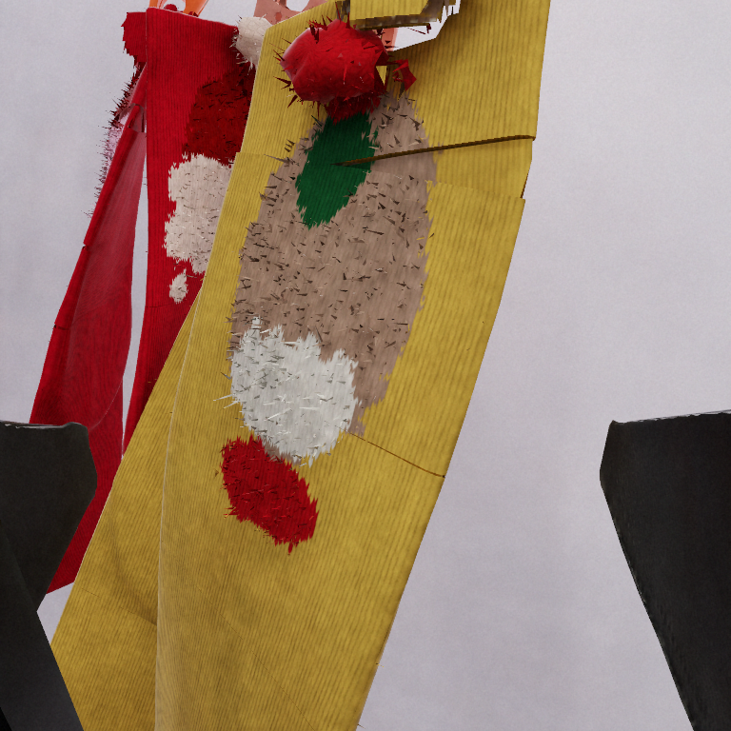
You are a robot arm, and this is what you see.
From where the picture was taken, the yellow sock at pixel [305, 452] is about 5.1 inches away.
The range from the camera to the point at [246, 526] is 5.6 inches.
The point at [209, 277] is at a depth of 5.9 inches.
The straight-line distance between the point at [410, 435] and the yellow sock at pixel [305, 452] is 0.9 inches.
